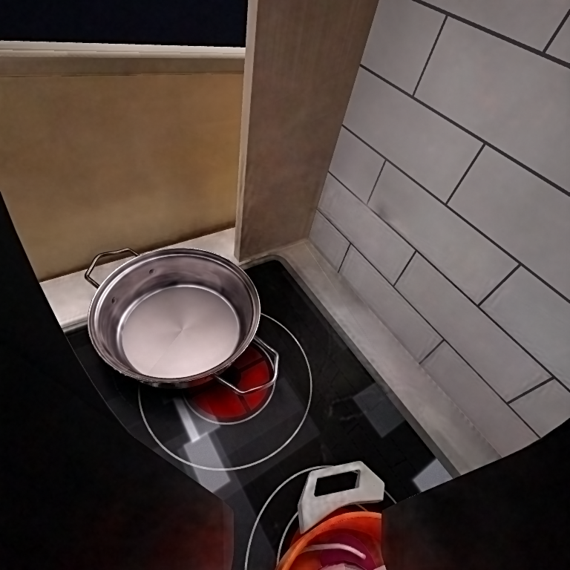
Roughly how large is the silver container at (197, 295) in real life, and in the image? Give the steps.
True span ~ 9.7 cm
Edges: (88, 311), (258, 324)
Span in the image = sqrt((258 - 88)**2 + (324 - 311)**2) = 170 px
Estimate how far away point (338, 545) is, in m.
0.147
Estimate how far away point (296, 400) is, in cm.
20.8
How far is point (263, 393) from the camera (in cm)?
20.7
